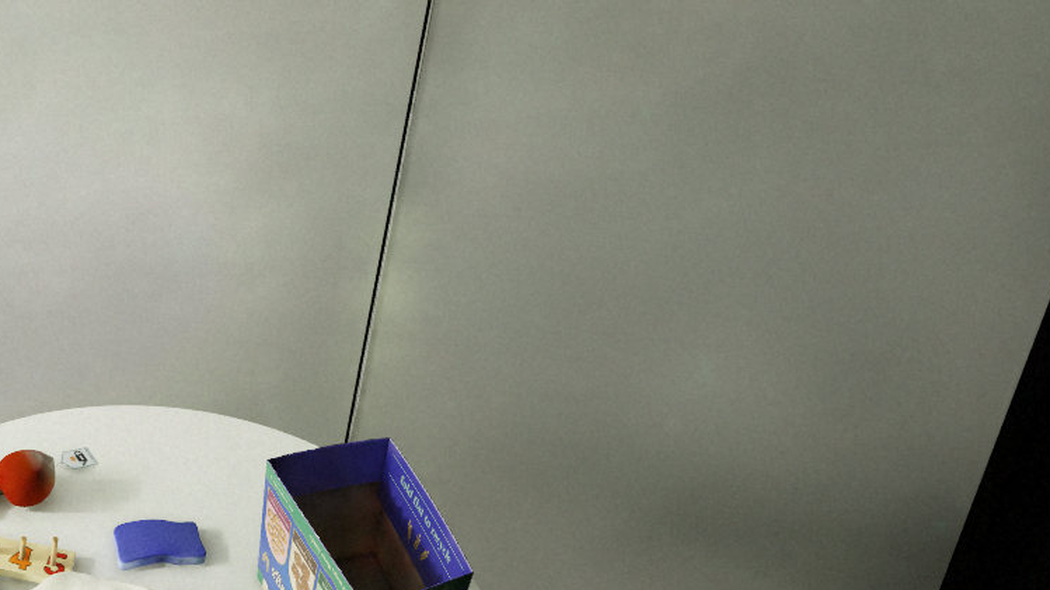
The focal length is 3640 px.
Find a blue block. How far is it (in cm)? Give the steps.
Location: (126, 538)
Edge pixels: (113, 546), (200, 539)
Size in the image = √((200 − 113)² + (546 − 539)²) = 87 px
Real size ≈ 11.5 cm
Distance = focal length × real size / size in the image = 3640 × 11.5 / 87 = 481.1 cm
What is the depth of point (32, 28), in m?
4.72
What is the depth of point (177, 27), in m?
4.75
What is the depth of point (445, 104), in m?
4.92
